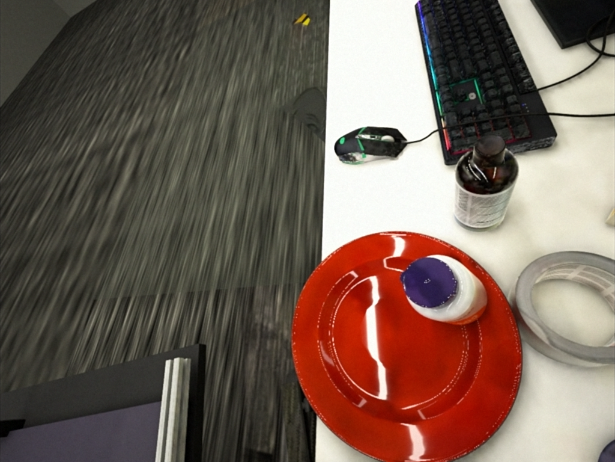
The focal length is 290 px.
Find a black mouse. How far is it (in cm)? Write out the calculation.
Location: (378, 142)
Endpoints: (334, 150), (404, 137)
Apparent size = √((404 − 334)² + (150 − 137)²) = 71 px
Real size ≈ 11.9 cm
Distance = focal length × real size ÷ apparent size = 290 × 11.9 ÷ 71 = 48.6 cm
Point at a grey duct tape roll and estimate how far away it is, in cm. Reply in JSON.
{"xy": [568, 261], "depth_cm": 28.4}
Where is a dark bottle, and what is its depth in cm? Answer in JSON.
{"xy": [488, 209], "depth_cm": 32.3}
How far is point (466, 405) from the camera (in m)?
0.292
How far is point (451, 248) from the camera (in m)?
0.358
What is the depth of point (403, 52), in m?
0.590
